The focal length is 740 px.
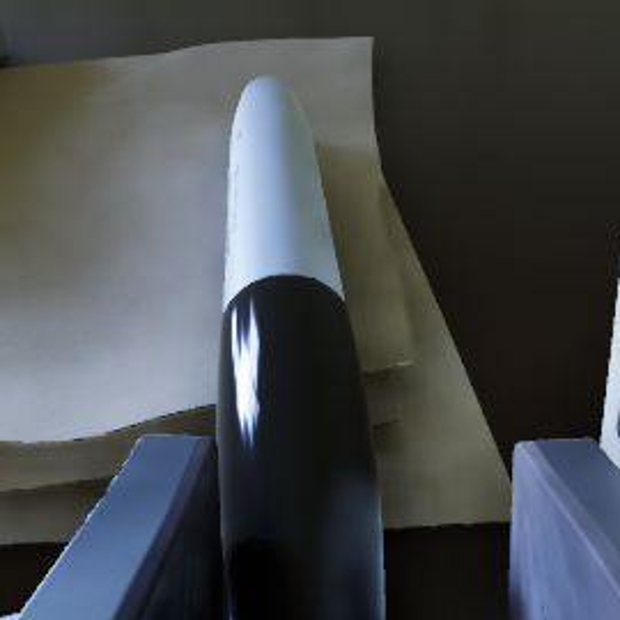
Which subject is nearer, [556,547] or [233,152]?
[556,547]

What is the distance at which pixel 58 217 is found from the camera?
0.15 meters

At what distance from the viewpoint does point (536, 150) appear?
0.17 meters

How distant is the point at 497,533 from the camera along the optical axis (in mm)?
92

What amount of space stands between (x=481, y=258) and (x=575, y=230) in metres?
0.02

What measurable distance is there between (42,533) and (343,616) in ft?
0.15

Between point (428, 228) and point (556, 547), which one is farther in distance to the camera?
point (428, 228)

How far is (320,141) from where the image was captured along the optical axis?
0.17 m

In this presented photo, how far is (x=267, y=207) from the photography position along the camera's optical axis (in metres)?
0.12

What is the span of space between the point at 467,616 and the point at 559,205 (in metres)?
0.10

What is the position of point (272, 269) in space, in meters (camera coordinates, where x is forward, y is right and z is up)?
(0.102, -0.005, 0.006)

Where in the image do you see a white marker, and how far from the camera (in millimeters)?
(281, 136), 138 millimeters

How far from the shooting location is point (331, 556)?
6.8 centimetres

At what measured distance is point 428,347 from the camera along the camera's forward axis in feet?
0.39

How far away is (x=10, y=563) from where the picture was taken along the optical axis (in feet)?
0.30

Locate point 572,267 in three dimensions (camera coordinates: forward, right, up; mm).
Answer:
(135, 49, 8)

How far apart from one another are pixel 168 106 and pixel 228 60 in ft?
0.12

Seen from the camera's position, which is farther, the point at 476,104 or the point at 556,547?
the point at 476,104
